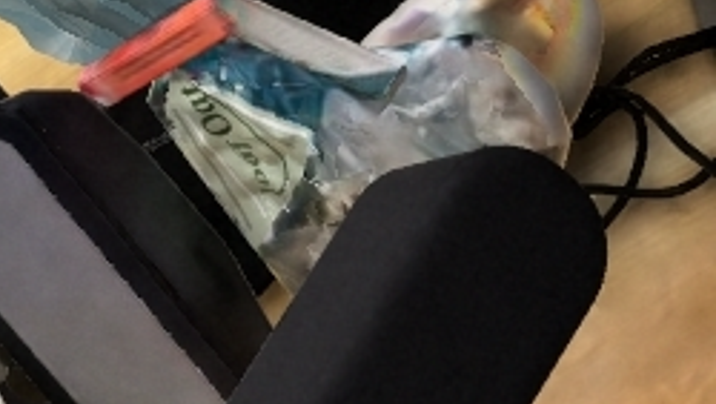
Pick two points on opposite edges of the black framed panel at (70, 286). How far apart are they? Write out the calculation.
Physical span ~ 7.2 cm
Endpoints: (3, 343), (181, 192)
Apparent span = sqrt((181 - 3)**2 + (343 - 192)**2) = 233 px
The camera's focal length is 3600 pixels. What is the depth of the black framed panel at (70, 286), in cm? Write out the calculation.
Depth = focal length * physical span / apparent span = 3600 * 7.2 / 233 = 111.2 cm
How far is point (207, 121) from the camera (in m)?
1.10
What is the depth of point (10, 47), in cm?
138.4
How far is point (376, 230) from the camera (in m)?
0.53
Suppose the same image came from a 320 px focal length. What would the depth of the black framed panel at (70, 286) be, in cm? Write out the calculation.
Depth = focal length * physical span / apparent span = 320 * 7.2 / 233 = 9.9 cm
